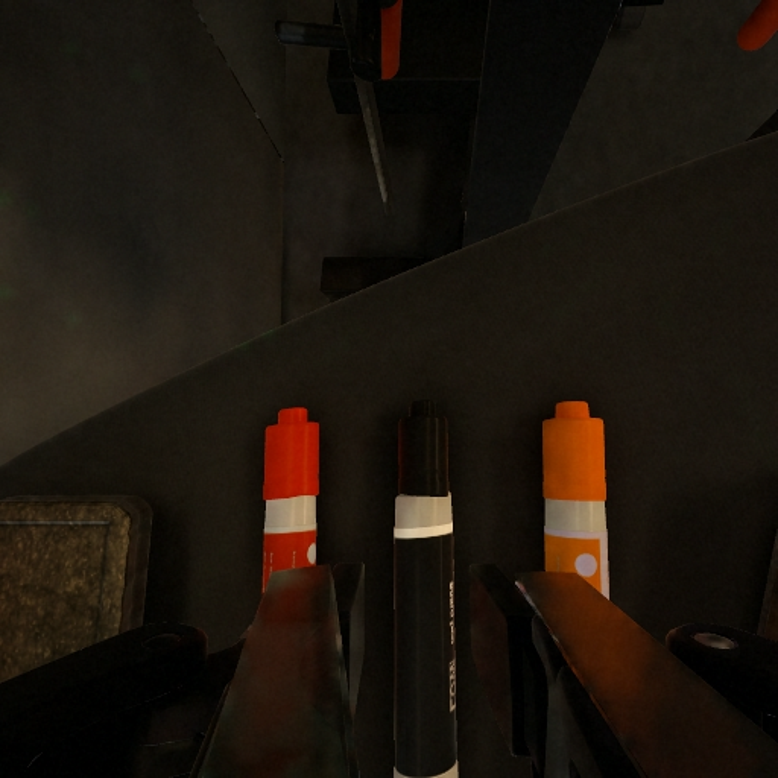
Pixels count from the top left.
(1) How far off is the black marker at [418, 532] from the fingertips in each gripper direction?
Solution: right 2 mm, up 13 mm and forward 22 mm
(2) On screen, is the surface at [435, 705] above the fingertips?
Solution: no
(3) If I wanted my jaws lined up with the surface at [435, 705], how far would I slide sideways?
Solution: right 7 mm
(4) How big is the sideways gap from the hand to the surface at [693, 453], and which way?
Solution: right 91 mm
